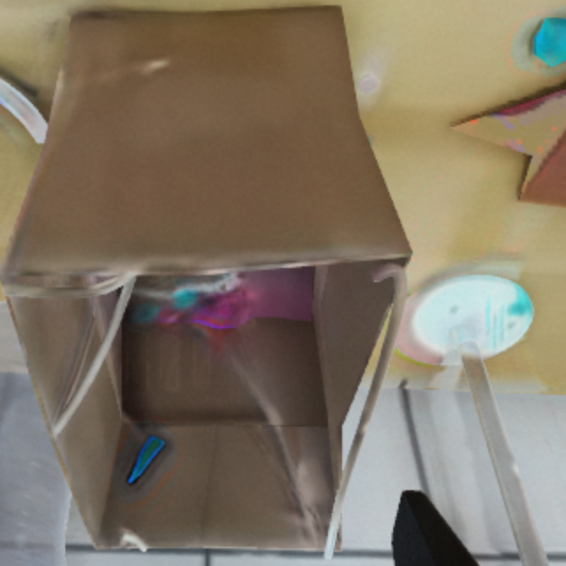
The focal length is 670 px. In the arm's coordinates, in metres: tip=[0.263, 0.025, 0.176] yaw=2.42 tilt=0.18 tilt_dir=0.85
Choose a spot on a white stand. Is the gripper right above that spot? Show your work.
White stand: pixel (454, 335)
Where the gripper would land: (200, 70)
Gap right in the image ≈ 0.111 m
Gap up in the image ≈ -0.137 m
Image right, in the arm's axes = (cos(yaw), sin(yaw)) = (cos(2.42), sin(2.42)) = (-0.751, 0.661)
Image up, in the arm's axes = (-sin(yaw), cos(yaw)) = (-0.661, -0.751)
Move = gap right * image right + gap up * image up = 0.111 * (-0.751, 0.661) + (-0.137) * (-0.661, -0.751) = (0.007, 0.176) m
Target = tip + move = (0.263, 0.025) + (0.007, 0.176) = (0.270, 0.201) m
Distance to move = sqrt(0.007^2 + 0.176^2) = 0.176 m
Lined up (within 0.02 m)? 0.176 >= 0.02, so no
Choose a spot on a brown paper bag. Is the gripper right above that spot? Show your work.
Brown paper bag: pixel (210, 187)
Where the gripper would land: (200, 70)
Gap right in the image ≈ 0.004 m
Gap up in the image ≈ 0.013 m (measured parallel to the ground, though from here the point appears below the landing spot)
Image right, in the arm's axes = (cos(yaw), sin(yaw)) = (cos(2.42), sin(2.42)) = (-0.751, 0.661)
Image up, in the arm's axes = (-sin(yaw), cos(yaw)) = (-0.661, -0.751)
Move = gap right * image right + gap up * image up = 0.004 * (-0.751, 0.661) + 0.013 * (-0.661, -0.751) = (-0.012, -0.007) m
Target = tip + move = (0.263, 0.025) + (-0.012, -0.007) = (0.251, 0.018) m
Distance to move = sqrt((-0.012)^2 + (-0.007)^2) = 0.014 m
Lined up (within 0.02 m)? 0.014 < 0.02, so yes
